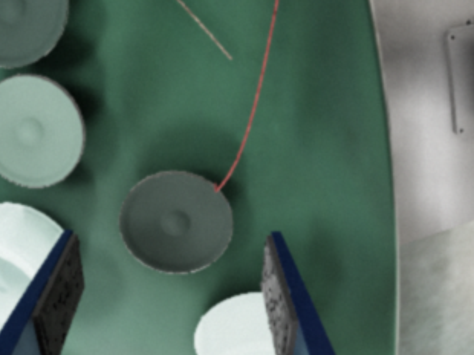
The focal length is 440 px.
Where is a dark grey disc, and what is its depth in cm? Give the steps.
Location: (156, 218)
Edge pixels: (119, 222), (232, 222)
Size in pixels = 232 - 119 = 113 px
Physical size ≈ 5.1 cm
Depth = focal length × physical size / size in pixels = 440 × 5.1 / 113 = 19.9 cm
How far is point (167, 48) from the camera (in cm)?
18.9
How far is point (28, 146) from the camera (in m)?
0.186
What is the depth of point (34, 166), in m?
0.187
